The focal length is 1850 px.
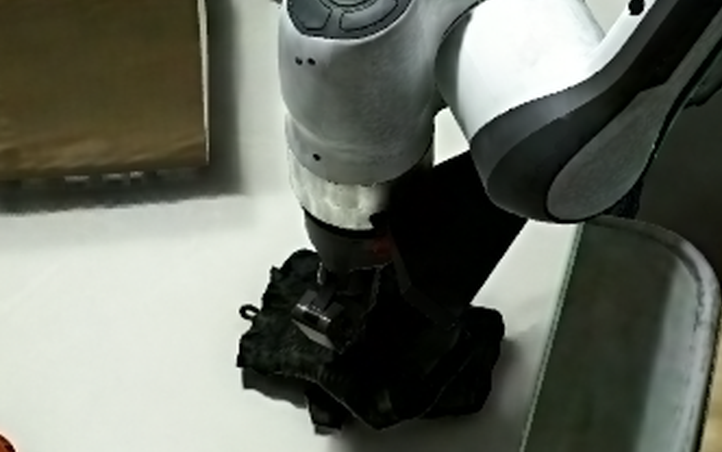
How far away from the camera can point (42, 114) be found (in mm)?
1340

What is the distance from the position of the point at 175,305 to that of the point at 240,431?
11.6cm

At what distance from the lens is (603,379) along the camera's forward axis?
1609 millimetres

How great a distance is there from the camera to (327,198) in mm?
1097

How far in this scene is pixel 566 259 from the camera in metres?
1.368

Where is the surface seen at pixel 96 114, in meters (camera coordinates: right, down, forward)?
(-0.193, -0.082, 1.344)

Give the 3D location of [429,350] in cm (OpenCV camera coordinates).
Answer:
(4.6, 8.4, 124.9)

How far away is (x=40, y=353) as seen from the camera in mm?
1324

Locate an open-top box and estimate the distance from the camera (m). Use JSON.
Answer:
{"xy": [22, 57], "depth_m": 1.288}

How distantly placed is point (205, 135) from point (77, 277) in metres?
0.142

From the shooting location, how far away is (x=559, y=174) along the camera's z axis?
992 millimetres

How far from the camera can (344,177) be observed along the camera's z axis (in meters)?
1.074

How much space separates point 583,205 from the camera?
1013mm
